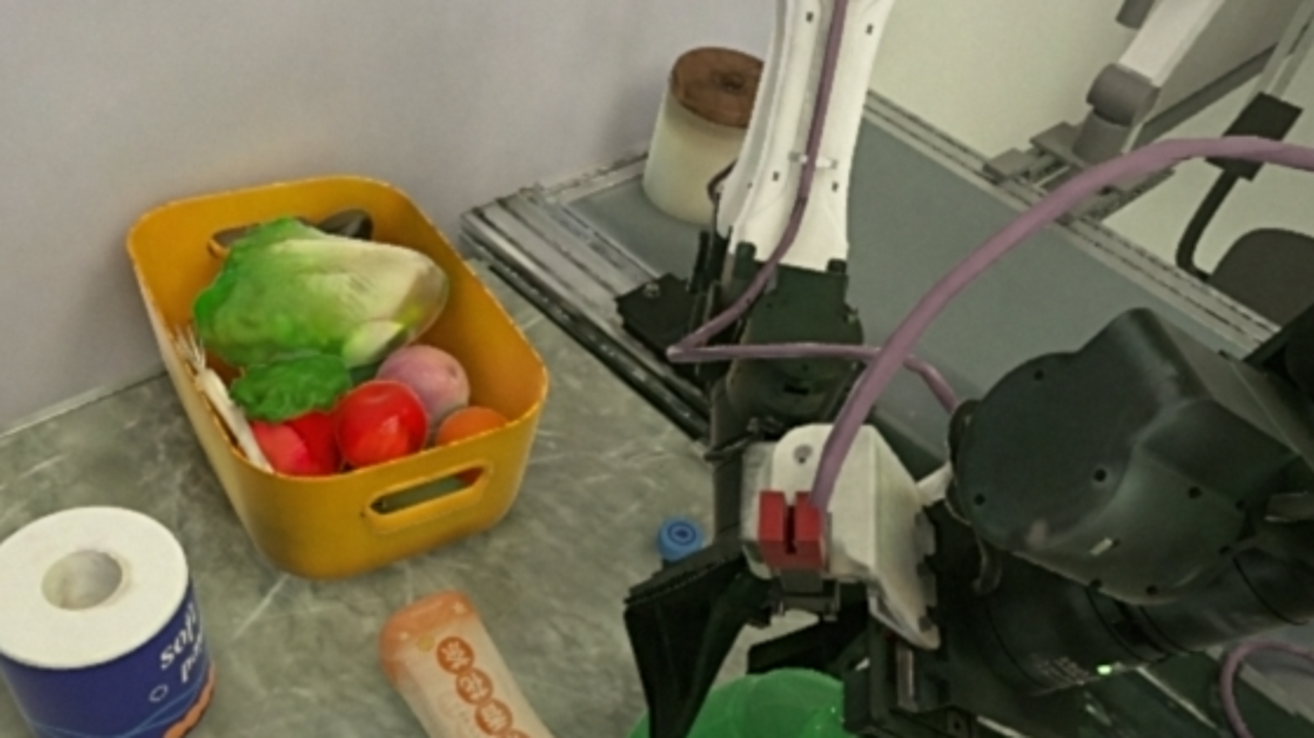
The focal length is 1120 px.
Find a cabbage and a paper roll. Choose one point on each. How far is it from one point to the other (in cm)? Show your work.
Cabbage: at (259, 276), depth ≈ 77.8 cm
Paper roll: at (97, 647), depth ≈ 56.1 cm
Offset in the image plane ≈ 21.6 cm
Depth offset = 77.8 − 56.1 = 21.7 cm
Straight-line distance = √(offset in the image plane² + depth offset²) = √(21.6² + 21.7²) = 30.6 cm
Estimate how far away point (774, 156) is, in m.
0.616
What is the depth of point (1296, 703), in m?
0.790
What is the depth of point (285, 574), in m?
0.745
